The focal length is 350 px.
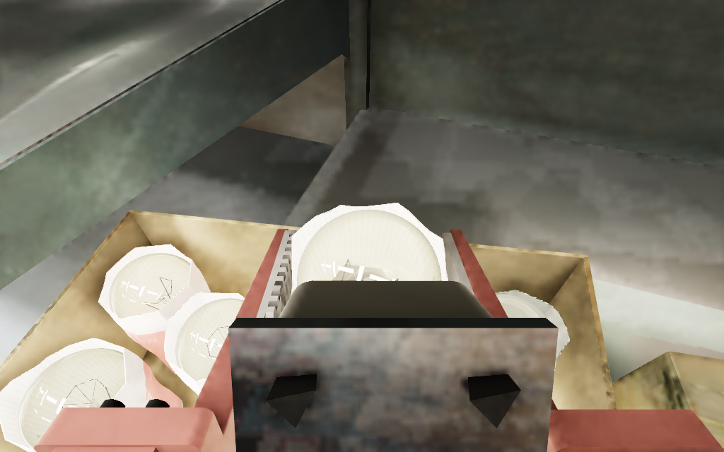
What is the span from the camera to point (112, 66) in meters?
0.194

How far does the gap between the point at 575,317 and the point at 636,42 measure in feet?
1.076

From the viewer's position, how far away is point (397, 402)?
3.0cm

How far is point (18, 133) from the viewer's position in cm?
14.8

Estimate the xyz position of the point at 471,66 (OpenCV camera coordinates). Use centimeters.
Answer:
(13.1, -19.0, 41.7)

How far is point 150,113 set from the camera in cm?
18.9

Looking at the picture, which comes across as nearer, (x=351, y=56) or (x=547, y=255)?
(x=547, y=255)

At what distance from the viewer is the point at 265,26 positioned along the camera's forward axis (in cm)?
26.6

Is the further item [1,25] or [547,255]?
[1,25]

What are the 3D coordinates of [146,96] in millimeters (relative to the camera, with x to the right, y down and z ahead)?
(-113, -68, 184)

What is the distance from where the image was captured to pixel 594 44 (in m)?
0.364

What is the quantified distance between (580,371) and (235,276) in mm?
222

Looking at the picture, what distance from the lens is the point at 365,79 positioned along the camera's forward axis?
1.509 feet

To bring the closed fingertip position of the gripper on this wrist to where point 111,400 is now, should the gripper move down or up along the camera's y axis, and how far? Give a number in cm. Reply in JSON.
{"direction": "down", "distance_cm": 2.1}

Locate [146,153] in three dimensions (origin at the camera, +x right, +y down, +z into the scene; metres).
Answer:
(-0.118, -0.040, 0.192)

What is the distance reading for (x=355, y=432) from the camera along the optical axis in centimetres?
3.0

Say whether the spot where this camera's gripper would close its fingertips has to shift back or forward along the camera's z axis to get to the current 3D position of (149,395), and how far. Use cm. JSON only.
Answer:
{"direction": "forward", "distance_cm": 5.1}

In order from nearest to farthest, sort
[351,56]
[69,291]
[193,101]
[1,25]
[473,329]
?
1. [473,329]
2. [69,291]
3. [193,101]
4. [1,25]
5. [351,56]

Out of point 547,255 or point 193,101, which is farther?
point 193,101

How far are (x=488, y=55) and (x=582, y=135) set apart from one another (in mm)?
154

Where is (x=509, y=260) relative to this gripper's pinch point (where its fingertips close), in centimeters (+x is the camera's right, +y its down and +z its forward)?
(8.2, 1.1, 7.4)

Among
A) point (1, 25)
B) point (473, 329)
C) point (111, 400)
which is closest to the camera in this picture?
point (473, 329)

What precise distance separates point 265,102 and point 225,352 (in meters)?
0.252

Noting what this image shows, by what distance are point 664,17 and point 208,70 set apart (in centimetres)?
41.0

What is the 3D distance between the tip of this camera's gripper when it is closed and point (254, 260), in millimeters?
137

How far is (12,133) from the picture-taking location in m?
0.148

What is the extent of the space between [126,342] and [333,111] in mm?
400
